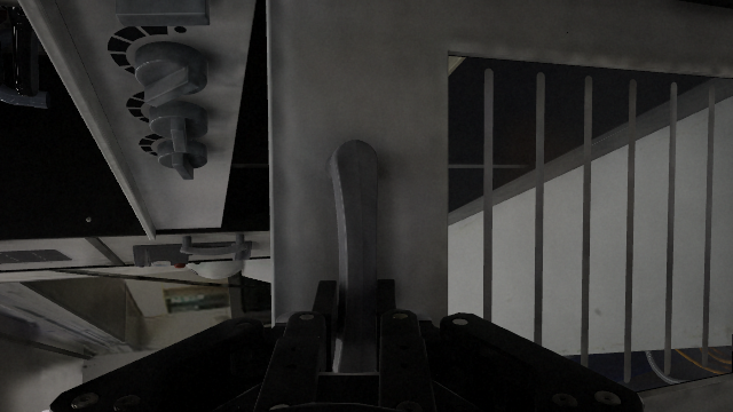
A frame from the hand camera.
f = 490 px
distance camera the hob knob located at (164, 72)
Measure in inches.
10.8 in.
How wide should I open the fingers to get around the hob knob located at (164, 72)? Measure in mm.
40 mm.
